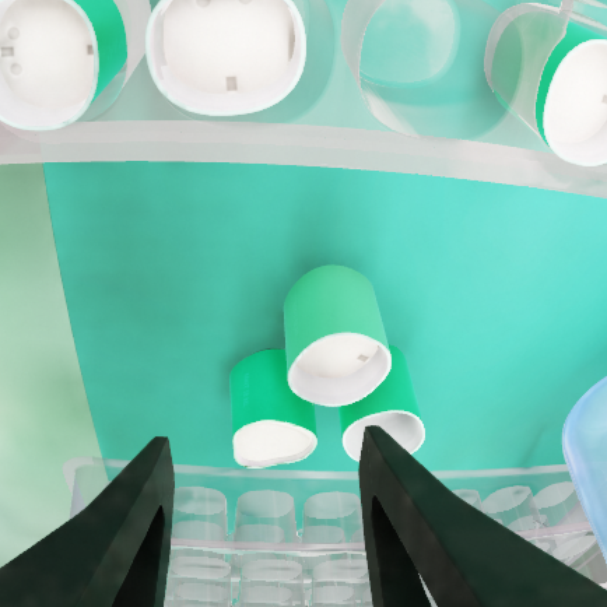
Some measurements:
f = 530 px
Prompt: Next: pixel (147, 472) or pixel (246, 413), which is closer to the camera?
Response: pixel (147, 472)

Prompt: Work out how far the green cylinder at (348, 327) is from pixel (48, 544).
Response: approx. 98 mm

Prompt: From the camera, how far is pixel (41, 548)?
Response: approx. 60 mm

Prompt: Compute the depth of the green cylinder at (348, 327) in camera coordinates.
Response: approx. 144 mm

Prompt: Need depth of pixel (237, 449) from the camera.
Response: approx. 178 mm

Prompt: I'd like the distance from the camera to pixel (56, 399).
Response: approx. 1325 mm

